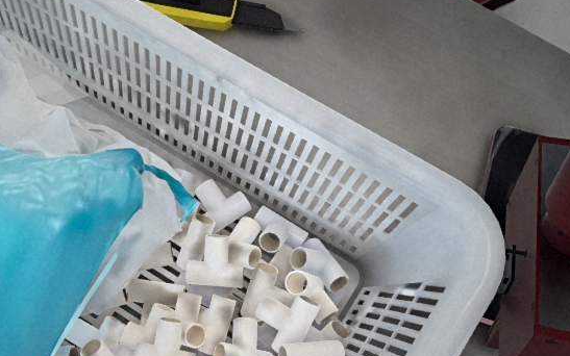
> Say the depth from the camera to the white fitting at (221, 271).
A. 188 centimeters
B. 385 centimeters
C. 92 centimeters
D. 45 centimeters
D. 45 centimeters
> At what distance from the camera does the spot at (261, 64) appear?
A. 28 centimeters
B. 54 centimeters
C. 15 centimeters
B. 54 centimeters
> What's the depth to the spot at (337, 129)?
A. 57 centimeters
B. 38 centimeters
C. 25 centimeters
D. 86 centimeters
B. 38 centimeters
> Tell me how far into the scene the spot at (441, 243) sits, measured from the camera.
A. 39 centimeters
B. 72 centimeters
A. 39 centimeters
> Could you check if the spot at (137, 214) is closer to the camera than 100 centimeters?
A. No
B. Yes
B. Yes
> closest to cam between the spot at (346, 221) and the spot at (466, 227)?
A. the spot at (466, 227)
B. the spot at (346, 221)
A. the spot at (466, 227)
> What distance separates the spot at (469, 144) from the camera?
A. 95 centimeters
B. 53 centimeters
B. 53 centimeters
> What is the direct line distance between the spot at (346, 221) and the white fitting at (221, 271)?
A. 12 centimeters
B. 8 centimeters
A. 12 centimeters
